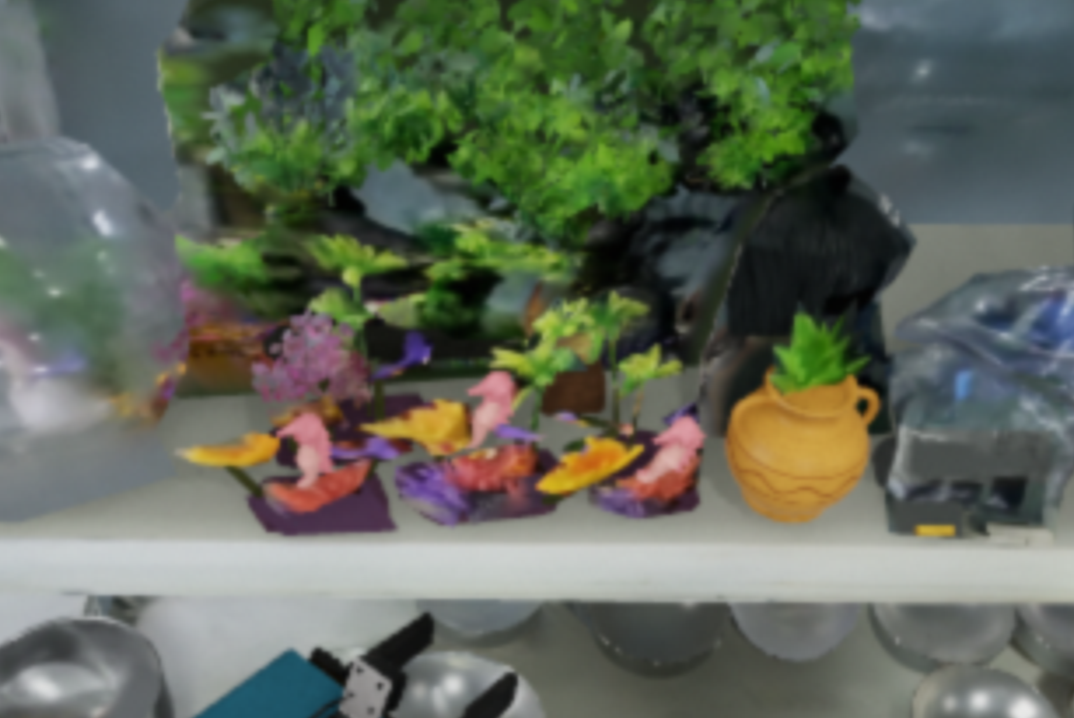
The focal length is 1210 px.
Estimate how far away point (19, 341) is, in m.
0.610
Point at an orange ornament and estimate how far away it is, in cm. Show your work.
Position in the image: (795, 467)
Edge pixels: (781, 521), (822, 320)
Apparent size = sqrt((822 - 781)**2 + (521 - 320)**2) = 205 px
Physical size ~ 10.4 cm
Distance from the camera = focal length * physical size / apparent size = 1210 * 10.4 / 205 = 61.4 cm
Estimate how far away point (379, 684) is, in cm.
64.9
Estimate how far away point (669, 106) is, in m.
0.576
